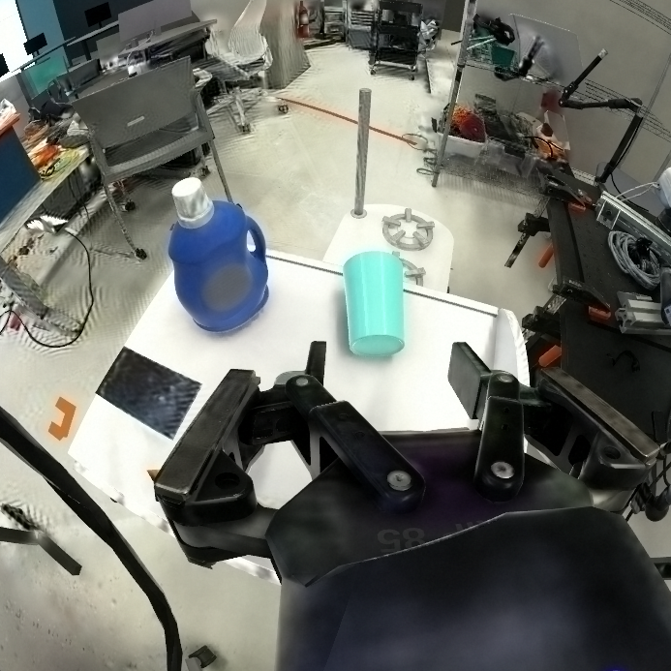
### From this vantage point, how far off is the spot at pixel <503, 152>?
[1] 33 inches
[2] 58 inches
2

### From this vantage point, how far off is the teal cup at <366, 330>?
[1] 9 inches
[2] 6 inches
1

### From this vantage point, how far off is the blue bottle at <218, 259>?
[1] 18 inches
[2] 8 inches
2

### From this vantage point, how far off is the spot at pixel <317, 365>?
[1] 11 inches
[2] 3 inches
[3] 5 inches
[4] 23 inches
3

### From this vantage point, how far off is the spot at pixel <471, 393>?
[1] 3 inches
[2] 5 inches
2

